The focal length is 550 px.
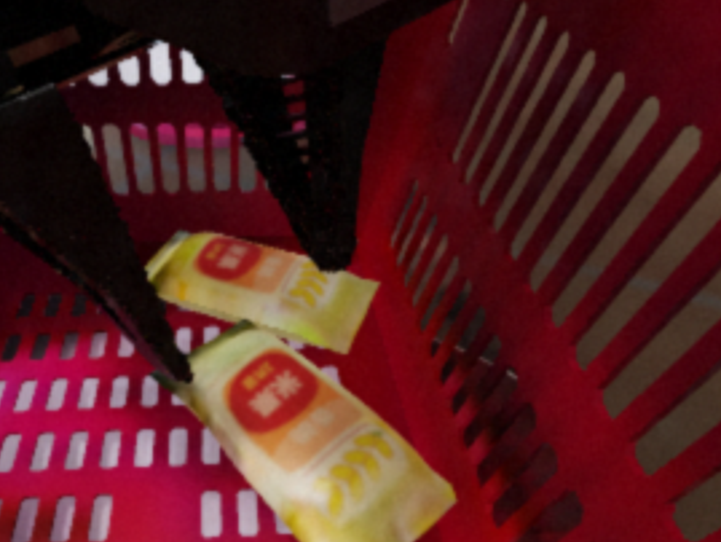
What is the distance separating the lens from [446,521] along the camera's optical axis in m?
0.16

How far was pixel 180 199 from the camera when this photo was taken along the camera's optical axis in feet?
0.82

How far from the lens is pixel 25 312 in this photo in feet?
0.71

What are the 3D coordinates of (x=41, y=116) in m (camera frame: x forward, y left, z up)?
(0.085, 0.053, 0.024)

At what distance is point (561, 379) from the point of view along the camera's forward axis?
0.429 ft

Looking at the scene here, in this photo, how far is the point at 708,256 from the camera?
0.10 metres

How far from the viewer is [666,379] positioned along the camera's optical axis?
107mm

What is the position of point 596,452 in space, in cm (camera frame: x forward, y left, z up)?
(11.8, -4.5, -3.8)

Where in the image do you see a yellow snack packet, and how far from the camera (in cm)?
(379, 505), 14.5 cm

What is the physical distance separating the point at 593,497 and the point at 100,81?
1.227 feet

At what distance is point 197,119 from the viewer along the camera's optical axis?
0.762 ft

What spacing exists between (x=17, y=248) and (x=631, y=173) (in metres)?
0.24

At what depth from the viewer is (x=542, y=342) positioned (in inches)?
5.47
